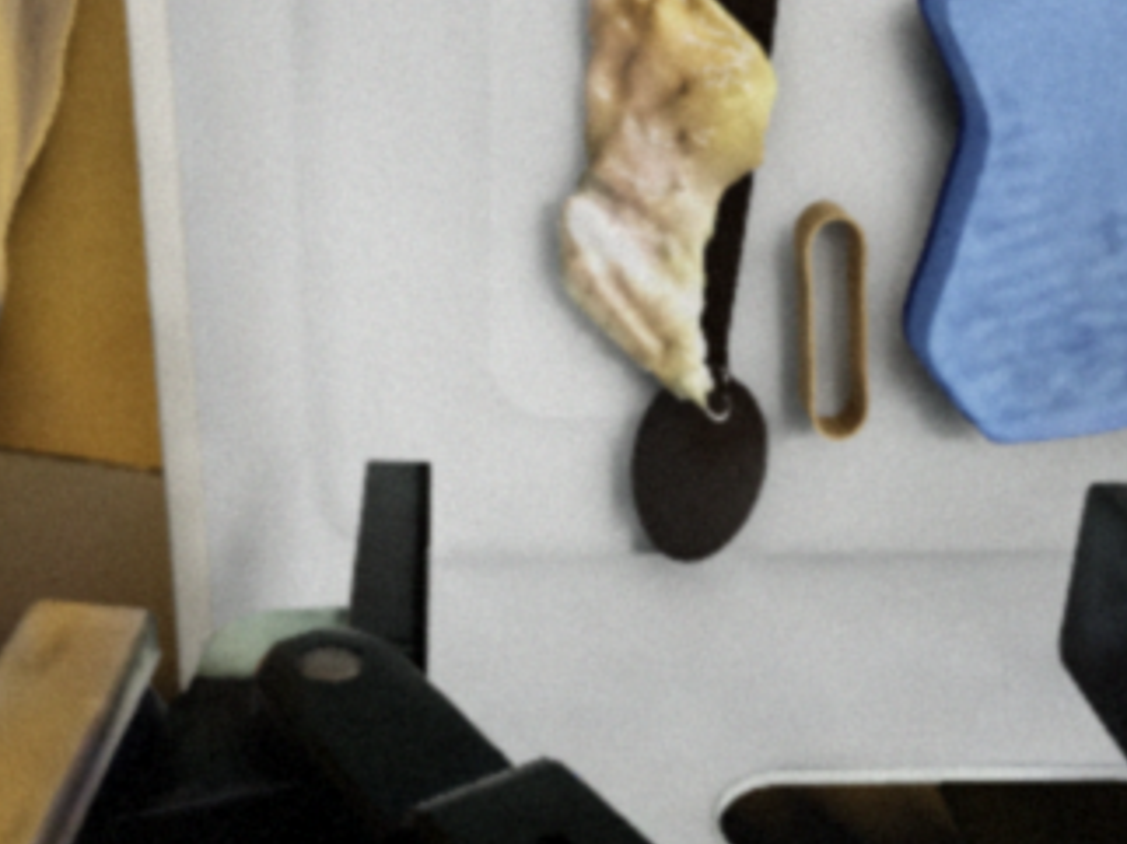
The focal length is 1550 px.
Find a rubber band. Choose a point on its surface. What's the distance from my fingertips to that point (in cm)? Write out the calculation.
Where the fingertips would meet: pixel (741, 525), depth ≈ 17.2 cm
Rubber band: pixel (824, 211), depth ≈ 35.6 cm
Ahead = object depth − fingertip depth = 35.6 − 17.2 = 18.4 cm
Right of the fingertips ≈ 5.5 cm
Down from the fingertips ≈ -5.0 cm
Straight-line distance = √(ahead² + right² + down²) = √(18.4² + 5.5² + (-5.0)²) = 19.8 cm
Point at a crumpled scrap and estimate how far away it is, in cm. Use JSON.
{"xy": [645, 166], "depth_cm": 35.1}
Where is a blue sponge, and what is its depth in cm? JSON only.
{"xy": [1048, 148], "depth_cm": 34.1}
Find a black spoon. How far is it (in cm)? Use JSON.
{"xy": [708, 488], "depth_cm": 37.5}
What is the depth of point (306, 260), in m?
0.370
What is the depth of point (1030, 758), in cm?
32.5
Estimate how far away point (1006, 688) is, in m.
0.348
